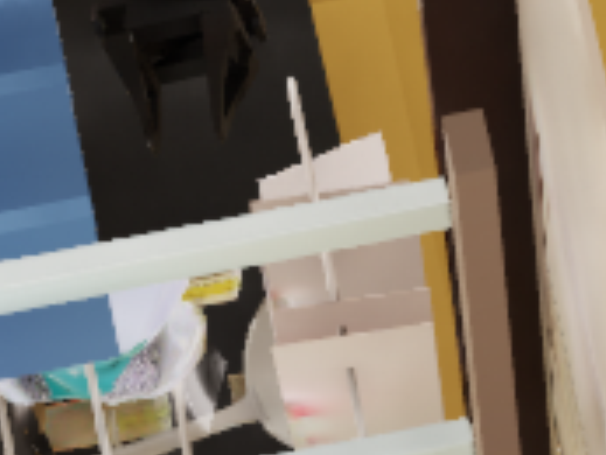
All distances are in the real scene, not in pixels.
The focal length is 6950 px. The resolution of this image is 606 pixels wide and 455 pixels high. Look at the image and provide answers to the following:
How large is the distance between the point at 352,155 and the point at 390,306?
0.391 ft

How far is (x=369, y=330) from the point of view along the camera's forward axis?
152.80 inches

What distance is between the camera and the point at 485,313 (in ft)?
11.811

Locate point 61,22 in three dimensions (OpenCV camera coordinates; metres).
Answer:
(-0.192, -0.162, 5.519)

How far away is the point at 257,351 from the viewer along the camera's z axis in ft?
14.553

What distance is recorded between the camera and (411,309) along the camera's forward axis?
12.699ft

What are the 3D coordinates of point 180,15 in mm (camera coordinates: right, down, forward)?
(-79, -136, 4470)

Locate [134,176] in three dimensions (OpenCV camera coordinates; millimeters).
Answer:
(-132, -40, 5452)

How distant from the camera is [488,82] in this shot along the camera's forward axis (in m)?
4.067

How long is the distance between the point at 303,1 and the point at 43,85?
1.877 metres

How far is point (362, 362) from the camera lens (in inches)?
151.87

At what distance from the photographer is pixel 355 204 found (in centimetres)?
357.8

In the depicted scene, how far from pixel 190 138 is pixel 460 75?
142.3 cm

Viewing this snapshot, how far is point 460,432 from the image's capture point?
3.836 meters

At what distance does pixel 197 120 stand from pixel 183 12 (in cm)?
100.0

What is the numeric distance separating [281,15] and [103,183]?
202mm

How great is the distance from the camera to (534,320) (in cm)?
436.4

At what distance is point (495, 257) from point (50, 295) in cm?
23.3
